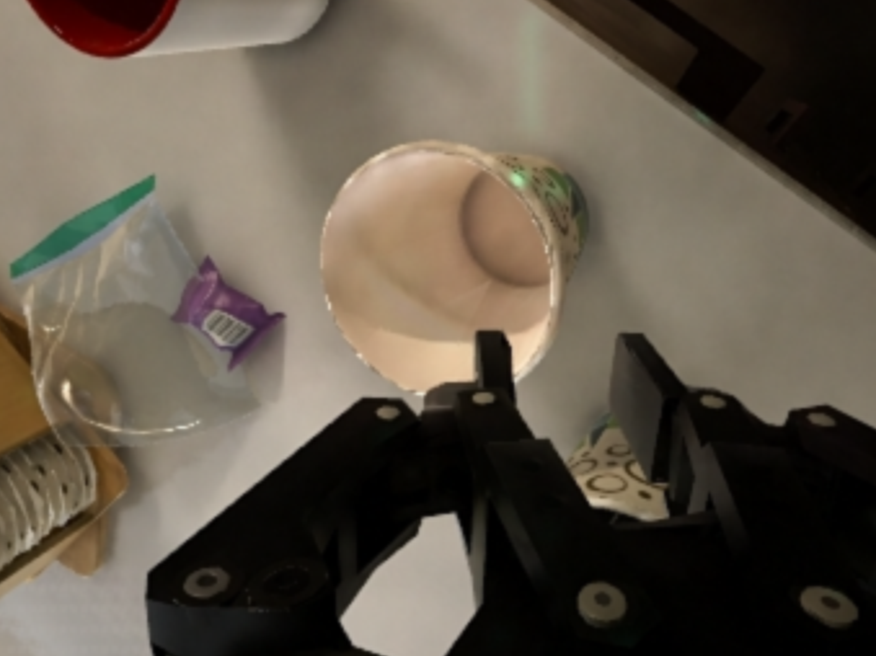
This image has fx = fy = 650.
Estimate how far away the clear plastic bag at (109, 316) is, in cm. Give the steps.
Actual size ≈ 15.7 cm
Edges: (64, 224), (172, 441)
Apparent size = √((172 − 64)² + (441 − 224)²) = 242 px
Depth = focal length × actual size ÷ apparent size = 650 × 15.7 ÷ 242 = 42.2 cm
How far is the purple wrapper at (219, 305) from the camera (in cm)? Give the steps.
Actual size ≈ 5.2 cm
Edges: (199, 285), (258, 344)
Apparent size = √((258 − 199)² + (344 − 285)²) = 83 px
Depth = focal length × actual size ÷ apparent size = 650 × 5.2 ÷ 83 = 40.7 cm
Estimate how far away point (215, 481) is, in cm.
47.2
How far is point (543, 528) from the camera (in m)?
0.085
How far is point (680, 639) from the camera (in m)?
0.076
